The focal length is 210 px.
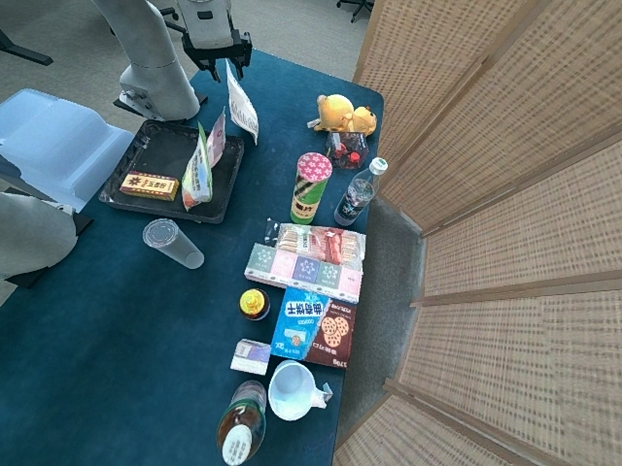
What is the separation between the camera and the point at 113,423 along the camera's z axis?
368mm

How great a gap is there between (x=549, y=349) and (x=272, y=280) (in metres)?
0.82

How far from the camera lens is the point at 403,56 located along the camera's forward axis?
83.2cm

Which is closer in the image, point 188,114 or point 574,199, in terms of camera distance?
point 188,114

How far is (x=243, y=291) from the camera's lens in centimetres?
48.8

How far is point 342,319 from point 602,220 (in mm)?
865

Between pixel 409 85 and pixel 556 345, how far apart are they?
41.20 inches

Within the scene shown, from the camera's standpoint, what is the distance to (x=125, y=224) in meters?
0.50

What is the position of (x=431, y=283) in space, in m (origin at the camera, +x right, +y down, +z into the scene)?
(0.719, 0.303, 1.243)

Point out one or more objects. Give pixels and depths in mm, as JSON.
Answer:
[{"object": "white sugar bag", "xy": [238, 99], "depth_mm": 550}, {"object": "blue brown food box", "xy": [321, 332], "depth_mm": 436}, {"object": "yellow plush toy", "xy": [342, 111], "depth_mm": 652}]

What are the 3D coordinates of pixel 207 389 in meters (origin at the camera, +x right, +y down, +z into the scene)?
(-0.202, 0.306, 0.407)

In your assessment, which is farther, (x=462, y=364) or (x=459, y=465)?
(x=462, y=364)

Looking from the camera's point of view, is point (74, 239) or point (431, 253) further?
point (431, 253)

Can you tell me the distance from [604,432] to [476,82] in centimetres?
109.7

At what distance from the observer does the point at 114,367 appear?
398 millimetres

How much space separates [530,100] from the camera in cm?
76.7

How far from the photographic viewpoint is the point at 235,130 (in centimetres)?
67.4

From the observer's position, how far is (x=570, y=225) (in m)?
0.71
